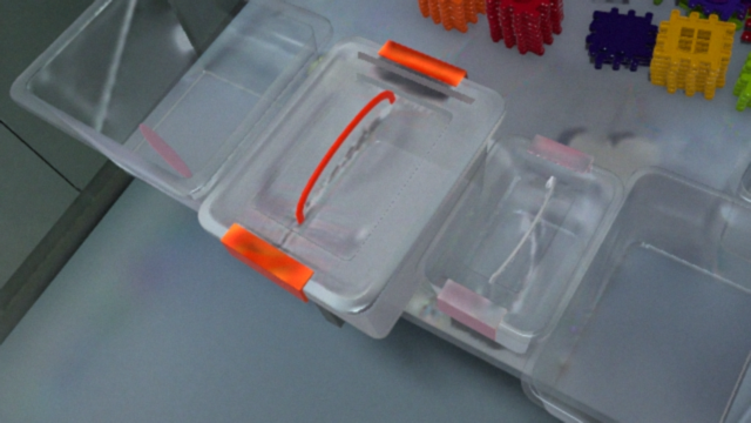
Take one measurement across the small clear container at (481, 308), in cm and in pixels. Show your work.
Actual size: about 13.6 cm
Edge pixels: (468, 326), (566, 145)
Apparent size = sqrt((566 - 468)^2 + (326 - 145)^2) = 206 px
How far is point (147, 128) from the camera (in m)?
0.465
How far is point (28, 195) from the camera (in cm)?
105.8
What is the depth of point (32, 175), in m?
1.050
